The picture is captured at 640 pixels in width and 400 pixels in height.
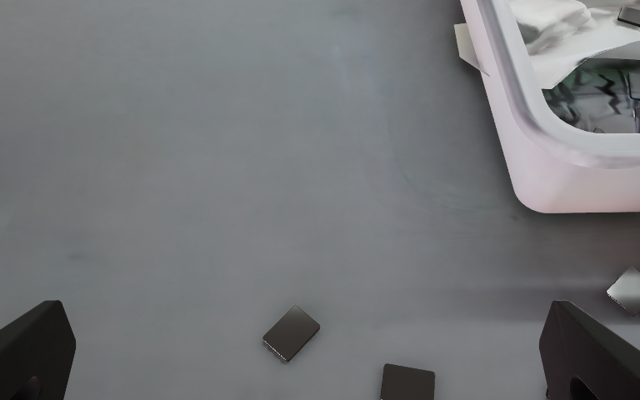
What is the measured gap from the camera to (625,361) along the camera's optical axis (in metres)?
0.089

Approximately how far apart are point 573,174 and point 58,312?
18.2cm

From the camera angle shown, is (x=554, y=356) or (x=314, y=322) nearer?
(x=554, y=356)

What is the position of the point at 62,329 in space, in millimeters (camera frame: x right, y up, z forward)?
(-52, -26, 114)

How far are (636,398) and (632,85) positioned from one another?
234 millimetres

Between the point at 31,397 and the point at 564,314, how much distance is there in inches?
4.03

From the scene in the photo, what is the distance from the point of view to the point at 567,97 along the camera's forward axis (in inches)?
10.69

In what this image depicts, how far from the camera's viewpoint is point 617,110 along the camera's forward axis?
0.265 m

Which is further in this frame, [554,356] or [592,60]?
[592,60]

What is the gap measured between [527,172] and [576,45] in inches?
4.52

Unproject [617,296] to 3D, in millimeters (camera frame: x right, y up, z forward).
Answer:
(117, -38, 220)

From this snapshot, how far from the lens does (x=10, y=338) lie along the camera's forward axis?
96 millimetres

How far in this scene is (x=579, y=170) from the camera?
0.209 meters

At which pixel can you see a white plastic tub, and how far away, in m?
(582, 164), 0.189 m

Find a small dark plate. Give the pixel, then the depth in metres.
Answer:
[282, 343], 0.207 metres

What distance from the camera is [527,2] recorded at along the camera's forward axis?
0.965 ft

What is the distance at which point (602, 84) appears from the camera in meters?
0.277

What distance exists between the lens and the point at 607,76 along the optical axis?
0.282 meters

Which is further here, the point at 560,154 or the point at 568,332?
the point at 560,154
